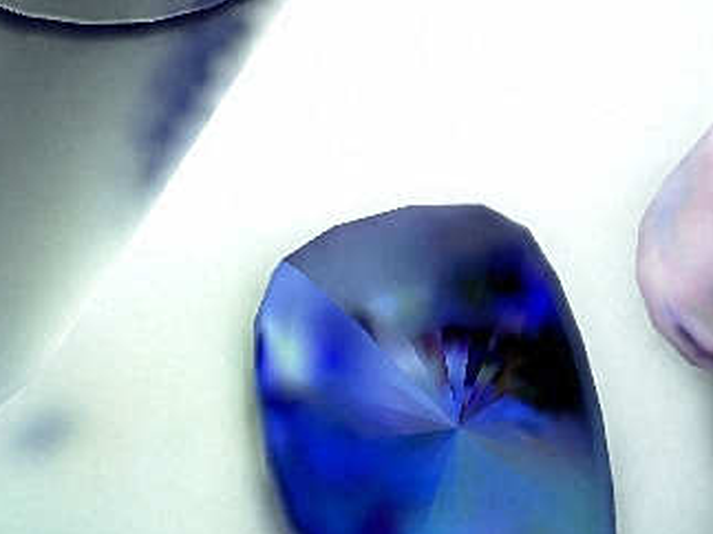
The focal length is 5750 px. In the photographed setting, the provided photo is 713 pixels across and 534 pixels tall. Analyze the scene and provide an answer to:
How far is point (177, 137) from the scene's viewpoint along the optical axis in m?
0.636

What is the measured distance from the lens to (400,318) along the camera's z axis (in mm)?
742

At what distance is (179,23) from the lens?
58.1 cm

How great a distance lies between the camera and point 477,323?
0.745 metres

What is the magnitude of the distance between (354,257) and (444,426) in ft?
0.083

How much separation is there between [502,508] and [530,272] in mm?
32

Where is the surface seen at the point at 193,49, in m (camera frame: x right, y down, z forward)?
(-0.017, -0.022, 0.592)

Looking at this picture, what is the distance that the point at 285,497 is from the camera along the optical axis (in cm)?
73.8

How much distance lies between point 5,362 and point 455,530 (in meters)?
0.066

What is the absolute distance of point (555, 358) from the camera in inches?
29.40

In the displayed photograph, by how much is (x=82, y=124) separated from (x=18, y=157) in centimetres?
1.2

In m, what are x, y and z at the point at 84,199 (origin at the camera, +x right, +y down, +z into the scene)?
(-0.030, -0.007, 0.639)

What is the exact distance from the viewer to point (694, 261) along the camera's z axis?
0.744m

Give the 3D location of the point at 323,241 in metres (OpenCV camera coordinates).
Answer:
(-0.004, -0.003, 0.746)

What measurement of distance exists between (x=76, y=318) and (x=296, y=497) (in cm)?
3.8

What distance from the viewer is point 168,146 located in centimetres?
63.7

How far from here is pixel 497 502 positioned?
2.424ft
